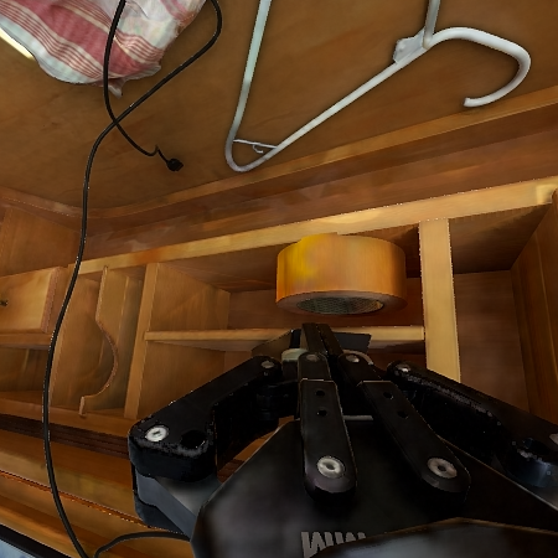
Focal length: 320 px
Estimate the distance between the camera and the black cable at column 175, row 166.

About 16.8 inches from the camera.

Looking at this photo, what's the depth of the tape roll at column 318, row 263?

It's roughly 10.2 inches from the lens.

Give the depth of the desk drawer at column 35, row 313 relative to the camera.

That's 15.4 inches.

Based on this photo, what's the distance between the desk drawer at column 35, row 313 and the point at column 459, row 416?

They're about 18.1 inches apart.

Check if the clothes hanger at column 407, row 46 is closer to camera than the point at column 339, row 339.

No.

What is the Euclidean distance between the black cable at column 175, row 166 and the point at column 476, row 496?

17.4 inches

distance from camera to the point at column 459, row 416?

It's about 4.2 inches away.

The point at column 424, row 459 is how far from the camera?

2.9 inches from the camera.

